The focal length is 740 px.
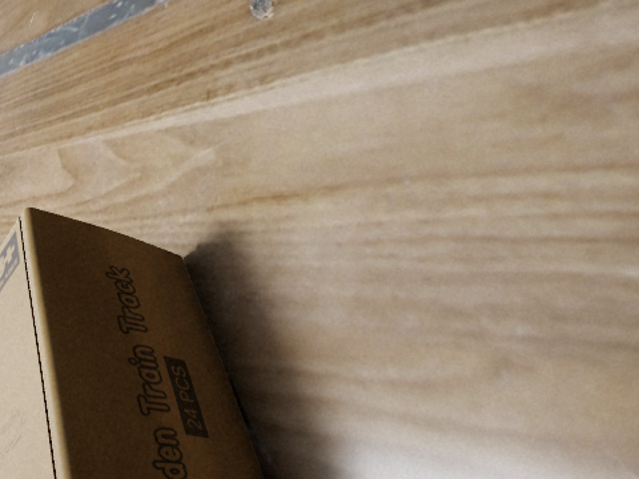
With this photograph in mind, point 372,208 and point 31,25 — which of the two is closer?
point 372,208

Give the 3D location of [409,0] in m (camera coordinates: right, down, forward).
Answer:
(0.030, -0.079, 0.244)

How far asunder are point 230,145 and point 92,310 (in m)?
0.10

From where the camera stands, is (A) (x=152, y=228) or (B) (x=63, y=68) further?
(B) (x=63, y=68)

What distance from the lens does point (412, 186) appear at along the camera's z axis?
0.730 feet

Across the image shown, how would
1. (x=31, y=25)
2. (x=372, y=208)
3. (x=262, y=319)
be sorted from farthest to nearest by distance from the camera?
(x=31, y=25) > (x=262, y=319) > (x=372, y=208)

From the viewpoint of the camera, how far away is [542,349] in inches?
7.05

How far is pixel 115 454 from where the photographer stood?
0.654 ft

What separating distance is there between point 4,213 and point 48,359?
0.935ft

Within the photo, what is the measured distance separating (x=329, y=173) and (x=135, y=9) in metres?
0.21

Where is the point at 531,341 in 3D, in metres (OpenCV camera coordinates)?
(0.052, 0.025, 0.182)

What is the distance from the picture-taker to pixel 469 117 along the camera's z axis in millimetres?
213

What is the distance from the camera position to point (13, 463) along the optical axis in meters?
0.21

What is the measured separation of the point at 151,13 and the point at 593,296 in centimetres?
29.1

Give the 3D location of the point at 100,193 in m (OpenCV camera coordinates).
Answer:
(-0.111, -0.023, 0.373)

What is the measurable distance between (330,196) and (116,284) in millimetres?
80

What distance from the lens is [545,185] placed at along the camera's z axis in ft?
0.62

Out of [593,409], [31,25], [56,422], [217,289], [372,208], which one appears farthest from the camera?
[31,25]

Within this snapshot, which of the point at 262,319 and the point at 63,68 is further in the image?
the point at 63,68

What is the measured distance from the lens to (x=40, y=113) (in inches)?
18.23

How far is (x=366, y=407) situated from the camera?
213mm

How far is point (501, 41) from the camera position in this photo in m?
0.21

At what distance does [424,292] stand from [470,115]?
5.3 cm
